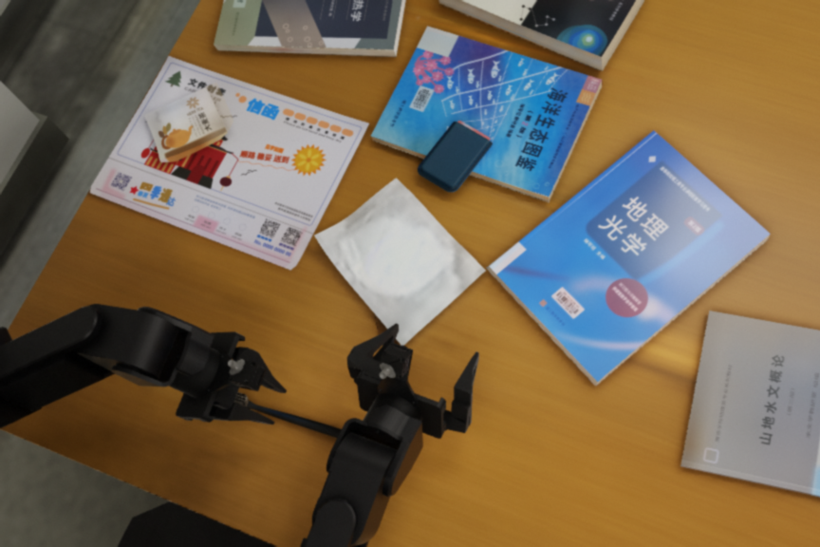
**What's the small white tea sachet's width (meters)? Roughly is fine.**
0.1 m

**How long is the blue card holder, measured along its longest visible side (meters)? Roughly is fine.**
0.1 m

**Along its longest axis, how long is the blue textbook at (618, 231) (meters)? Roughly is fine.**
0.3 m

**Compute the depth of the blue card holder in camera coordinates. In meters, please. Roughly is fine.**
1.4 m

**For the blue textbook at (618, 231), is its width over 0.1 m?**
yep

